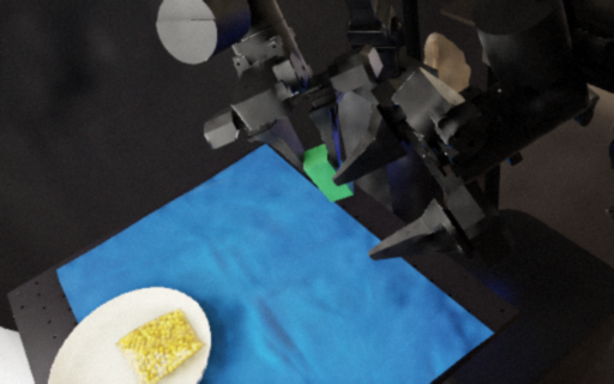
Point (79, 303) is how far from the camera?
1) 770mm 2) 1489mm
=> 1
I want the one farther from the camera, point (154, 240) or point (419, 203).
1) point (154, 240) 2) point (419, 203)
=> 2
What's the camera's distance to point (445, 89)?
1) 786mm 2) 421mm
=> 2
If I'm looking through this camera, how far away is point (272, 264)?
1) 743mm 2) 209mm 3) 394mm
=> 1
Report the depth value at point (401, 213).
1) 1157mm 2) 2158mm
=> 1
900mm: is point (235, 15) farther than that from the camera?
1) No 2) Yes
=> 1
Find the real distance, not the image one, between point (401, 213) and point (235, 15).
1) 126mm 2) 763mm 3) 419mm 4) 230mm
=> 2
